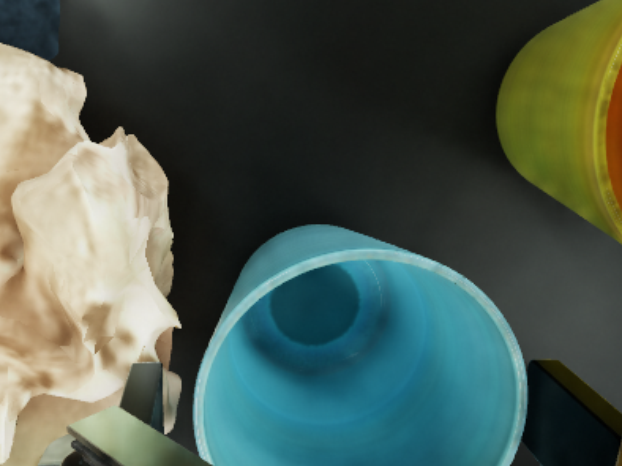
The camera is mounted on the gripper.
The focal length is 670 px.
Could you check which is nearer to the camera, the yellow cup located at [573, 78] or pixel [262, 86]? the yellow cup located at [573, 78]
Give me the depth of pixel [188, 334]. 9.2 in
Which is at less depth: pixel [180, 150] or pixel [57, 217]? pixel [57, 217]
I'd like the distance from the camera to pixel [150, 144]. 8.6 in
distance camera pixel [243, 92] 8.6 in
How far does pixel [242, 233] lie from the point of view of this shot? 9.0 in
How far are the yellow cup located at [573, 78] and pixel [262, 86] from each other? 3.8 in
